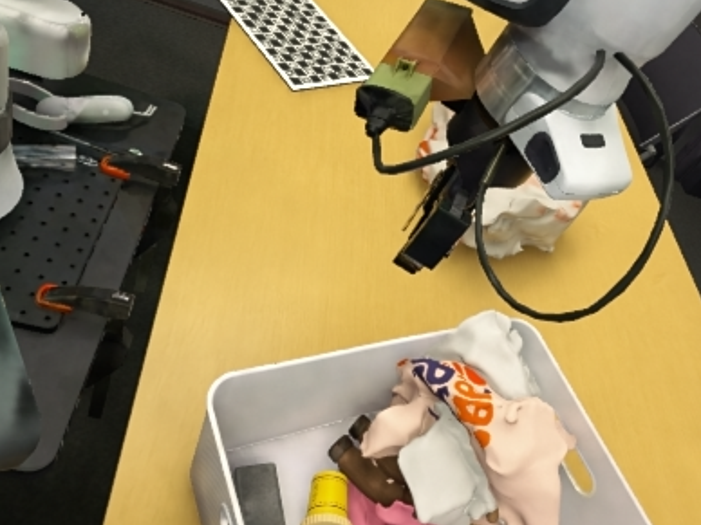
Q: Give the depth of the yellow can at <331, 491> relative to the camera. [m] No need to be exact.
A: 0.69
Q: In this picture, how far from the camera is the printed cloth at <508, 453>? [m] No need to be exact.
A: 0.63
Q: Is the separation between the white towel at <438, 459> and the camera under 0.3 m?
A: no
Q: What's the distance to point <168, 354> from the camera position? [m] No need to be exact.
A: 0.77
Q: I want the one farther from the camera, point <215, 156> or point <644, 58>.
A: point <215, 156>
